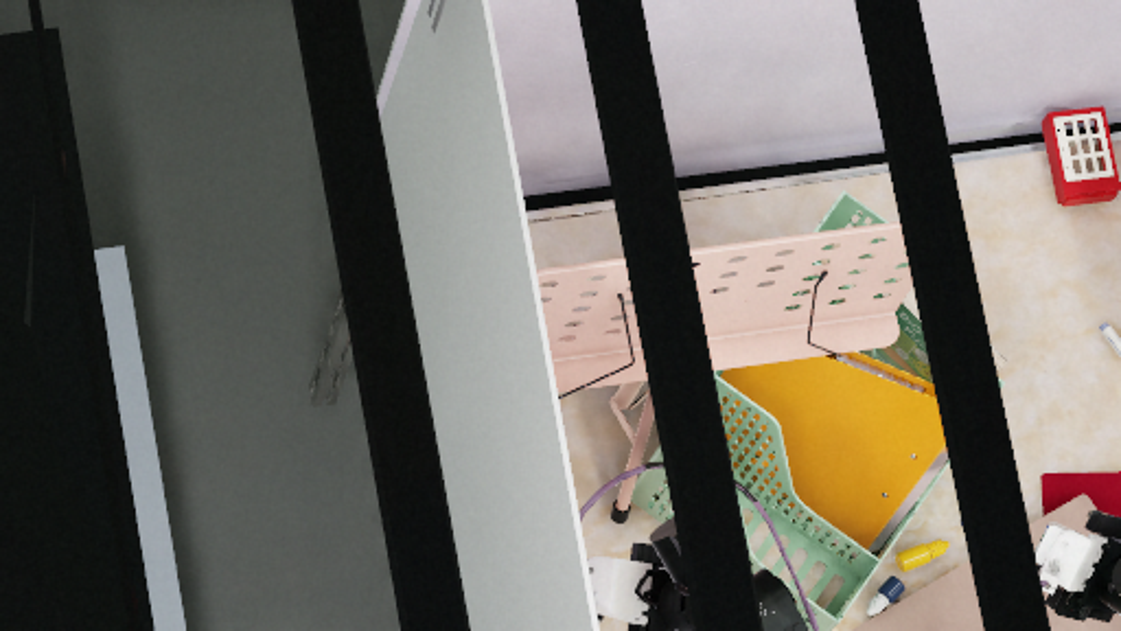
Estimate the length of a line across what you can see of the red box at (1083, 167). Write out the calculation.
Real span: about 10.6 cm
Edge pixels: (1072, 110), (1090, 203)
Span in the image = sqrt((1090 - 1072)^2 + (203 - 110)^2) = 95 px
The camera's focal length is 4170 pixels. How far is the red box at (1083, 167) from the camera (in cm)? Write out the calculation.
Distance = focal length * real span / span in the image = 4170 * 10.6 / 95 = 465.3 cm
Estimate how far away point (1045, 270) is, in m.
4.564
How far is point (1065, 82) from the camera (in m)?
4.516
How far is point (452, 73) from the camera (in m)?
3.766
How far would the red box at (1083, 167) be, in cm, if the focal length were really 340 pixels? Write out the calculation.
Distance = focal length * real span / span in the image = 340 * 10.6 / 95 = 37.9 cm
